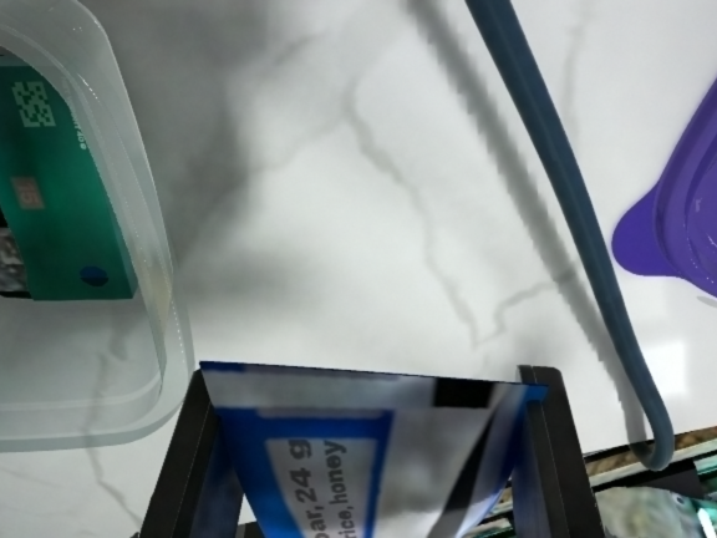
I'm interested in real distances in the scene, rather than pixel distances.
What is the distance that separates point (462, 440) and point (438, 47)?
0.531ft

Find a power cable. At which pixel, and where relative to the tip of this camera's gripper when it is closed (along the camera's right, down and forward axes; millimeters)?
[491, 21], offset (25, -74, 36)

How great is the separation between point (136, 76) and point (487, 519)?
1.833ft

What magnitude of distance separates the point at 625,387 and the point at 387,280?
133mm

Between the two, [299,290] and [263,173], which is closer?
[263,173]

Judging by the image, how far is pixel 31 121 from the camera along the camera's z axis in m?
0.23

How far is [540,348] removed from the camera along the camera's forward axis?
0.31m

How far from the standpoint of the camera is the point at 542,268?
0.28 m

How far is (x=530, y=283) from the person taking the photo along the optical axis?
28.9 cm

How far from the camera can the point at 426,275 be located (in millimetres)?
286

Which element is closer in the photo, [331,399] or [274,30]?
[331,399]

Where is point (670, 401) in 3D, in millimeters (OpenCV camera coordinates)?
(153, 65, 335)

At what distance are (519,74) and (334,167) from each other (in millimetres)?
106

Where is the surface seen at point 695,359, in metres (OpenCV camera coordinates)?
(0.157, 0.042, 0.318)

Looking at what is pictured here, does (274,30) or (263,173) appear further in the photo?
(263,173)

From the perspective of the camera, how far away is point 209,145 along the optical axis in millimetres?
250

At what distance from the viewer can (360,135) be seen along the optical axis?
0.25 m

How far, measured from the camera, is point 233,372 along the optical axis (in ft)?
0.30
